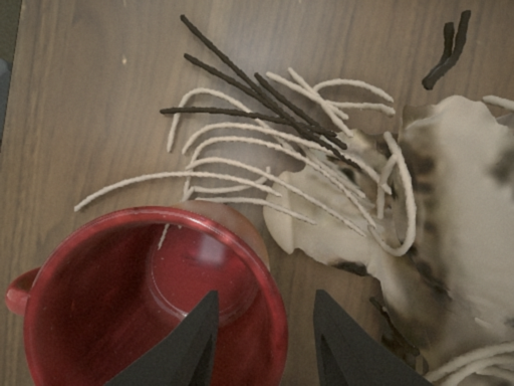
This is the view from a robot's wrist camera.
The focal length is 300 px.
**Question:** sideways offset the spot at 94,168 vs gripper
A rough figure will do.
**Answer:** 10 centimetres to the left

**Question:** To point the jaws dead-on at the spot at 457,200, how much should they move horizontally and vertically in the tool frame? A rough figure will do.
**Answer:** 7 centimetres to the right, then 4 centimetres up

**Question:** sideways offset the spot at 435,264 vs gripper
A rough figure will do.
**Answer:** 7 centimetres to the right

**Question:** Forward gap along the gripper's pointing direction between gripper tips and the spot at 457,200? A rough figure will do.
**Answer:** 1 centimetre

